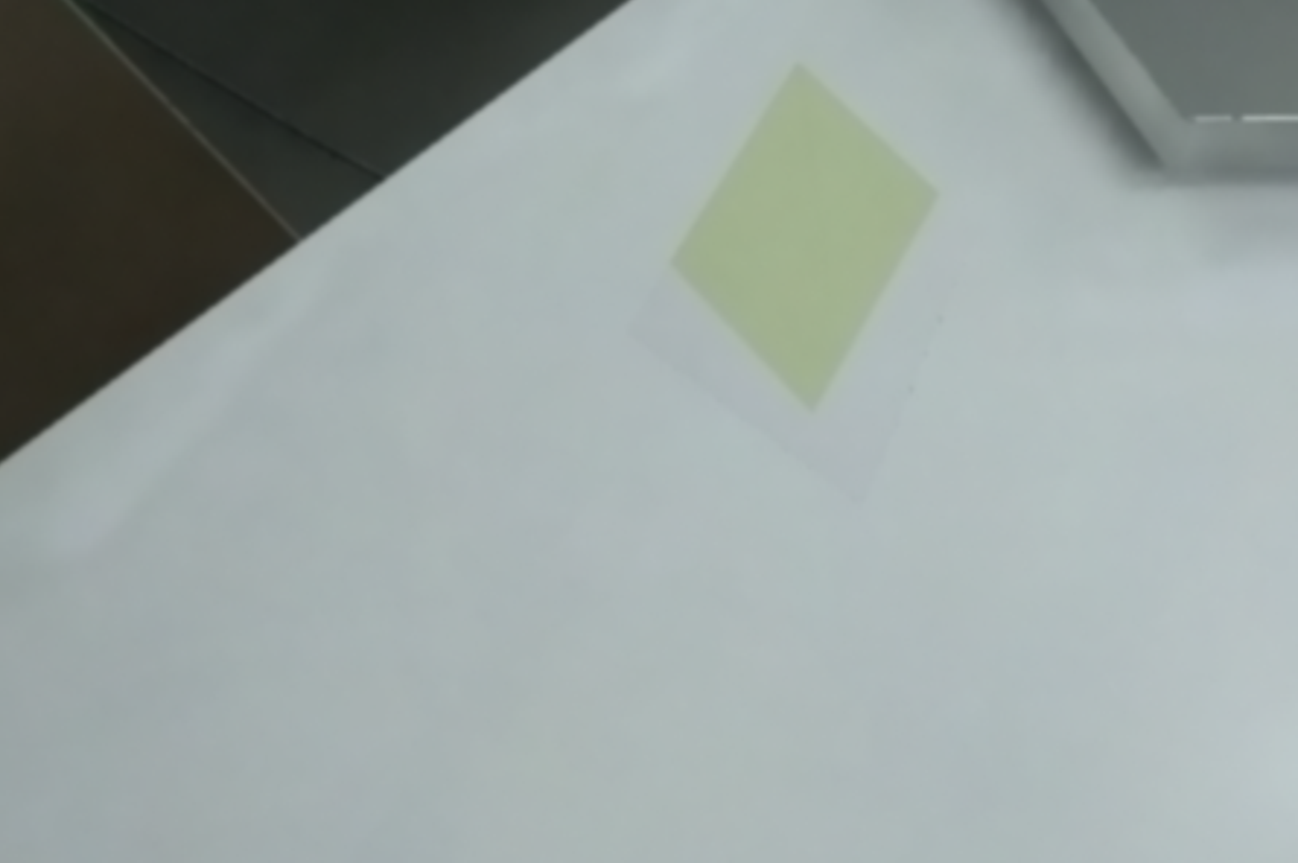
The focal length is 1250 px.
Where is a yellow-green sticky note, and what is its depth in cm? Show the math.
Position in the image: (826, 365)
Edges: (742, 419), (907, 161)
Size in pixels = sqrt((907 - 742)**2 + (419 - 161)**2) = 306 px
Physical size ~ 8.2 cm
Distance from the camera = focal length * physical size / size in pixels = 1250 * 8.2 / 306 = 33.5 cm
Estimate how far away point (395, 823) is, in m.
0.280
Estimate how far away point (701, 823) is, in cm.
27.4
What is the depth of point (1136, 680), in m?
0.276
